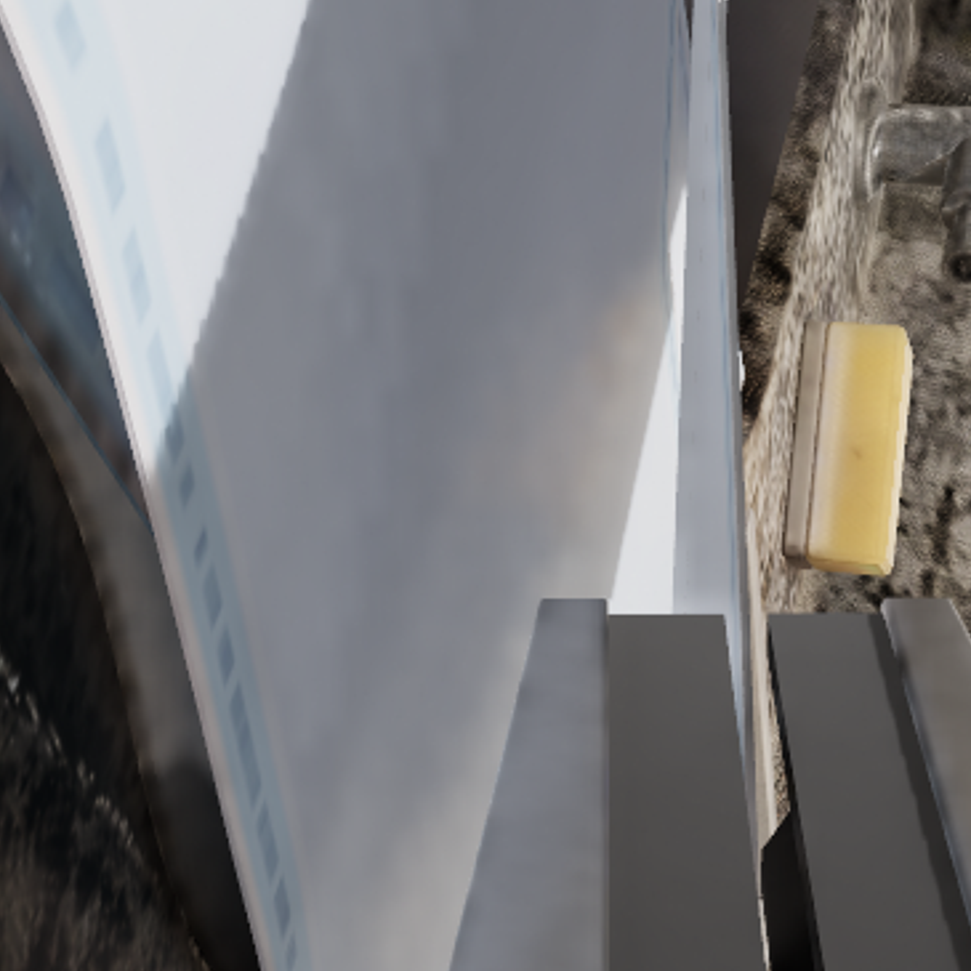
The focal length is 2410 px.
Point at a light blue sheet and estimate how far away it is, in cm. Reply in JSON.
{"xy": [724, 514], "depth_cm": 17.8}
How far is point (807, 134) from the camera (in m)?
0.81
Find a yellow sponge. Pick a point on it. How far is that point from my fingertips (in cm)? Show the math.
Where the fingertips would meet: at (744, 765), depth: about 15.7 cm
Yellow sponge: at (833, 520), depth: about 78.1 cm
Ahead = object depth - fingertip depth = 78.1 - 15.7 = 62.4 cm
Right of the fingertips: about 6.4 cm
Down from the fingertips: about -2.4 cm
Straight-line distance = sqrt(ahead^2 + right^2 + down^2) = sqrt(62.4^2 + 6.4^2 + (-2.4)^2) = 62.8 cm
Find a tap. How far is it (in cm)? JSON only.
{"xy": [937, 147], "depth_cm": 89.2}
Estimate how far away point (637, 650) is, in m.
0.15
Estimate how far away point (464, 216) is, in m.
0.29
